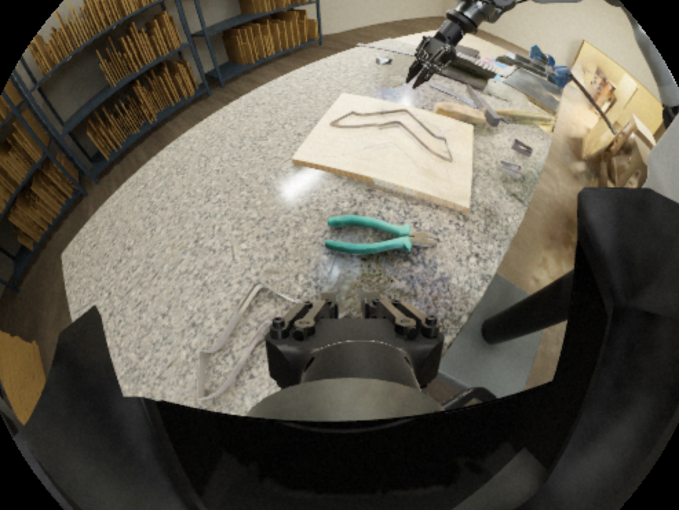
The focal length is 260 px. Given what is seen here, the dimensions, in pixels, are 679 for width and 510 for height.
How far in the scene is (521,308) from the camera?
2.346 feet

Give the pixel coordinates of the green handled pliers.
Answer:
(402, 241)

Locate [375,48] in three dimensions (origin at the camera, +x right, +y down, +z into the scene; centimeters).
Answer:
(13.4, -78.1, 76.2)

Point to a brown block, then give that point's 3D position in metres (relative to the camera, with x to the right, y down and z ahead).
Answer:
(478, 121), at (0.333, -0.319, 0.505)

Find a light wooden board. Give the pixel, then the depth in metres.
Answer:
[369, 153], 0.452 metres

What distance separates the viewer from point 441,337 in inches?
4.81

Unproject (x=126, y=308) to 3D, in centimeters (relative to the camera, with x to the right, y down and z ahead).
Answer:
(-38.1, 9.4, 34.7)

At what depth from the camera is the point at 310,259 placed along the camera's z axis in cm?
37.8

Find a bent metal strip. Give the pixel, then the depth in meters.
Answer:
(199, 383), 0.283 meters

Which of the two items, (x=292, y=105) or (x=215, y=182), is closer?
(x=215, y=182)

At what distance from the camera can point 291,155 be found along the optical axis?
1.578 feet

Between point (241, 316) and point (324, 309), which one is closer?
point (324, 309)

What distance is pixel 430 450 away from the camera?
0.014m

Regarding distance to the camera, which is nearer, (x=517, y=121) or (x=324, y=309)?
(x=324, y=309)

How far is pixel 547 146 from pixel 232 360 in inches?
33.90

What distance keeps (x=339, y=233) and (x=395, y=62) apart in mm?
709

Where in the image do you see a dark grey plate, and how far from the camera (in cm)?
(521, 79), 70.4 cm

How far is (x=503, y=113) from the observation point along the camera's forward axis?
53.2 cm

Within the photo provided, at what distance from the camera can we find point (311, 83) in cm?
62.4

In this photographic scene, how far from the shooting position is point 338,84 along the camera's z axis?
0.614m

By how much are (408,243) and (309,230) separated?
5.97 inches

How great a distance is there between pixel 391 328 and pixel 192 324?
12.85 inches
